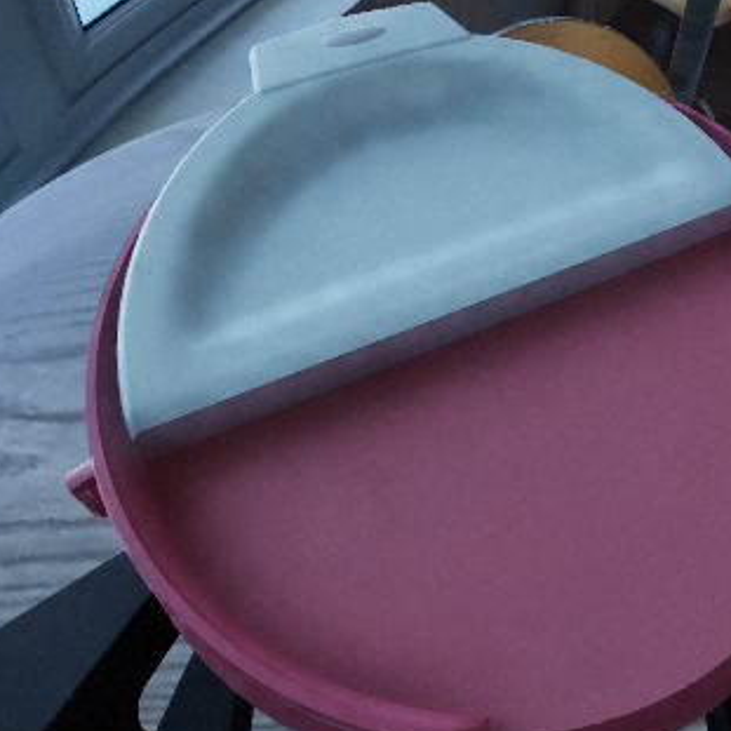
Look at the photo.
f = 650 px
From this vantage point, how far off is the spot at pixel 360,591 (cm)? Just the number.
5.2
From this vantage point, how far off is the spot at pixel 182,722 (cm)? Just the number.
9.6
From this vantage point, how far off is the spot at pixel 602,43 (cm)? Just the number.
58.0
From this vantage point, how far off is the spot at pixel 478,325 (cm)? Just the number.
6.4
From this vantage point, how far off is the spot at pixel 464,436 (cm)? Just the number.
5.9
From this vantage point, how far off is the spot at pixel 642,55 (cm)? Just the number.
59.2
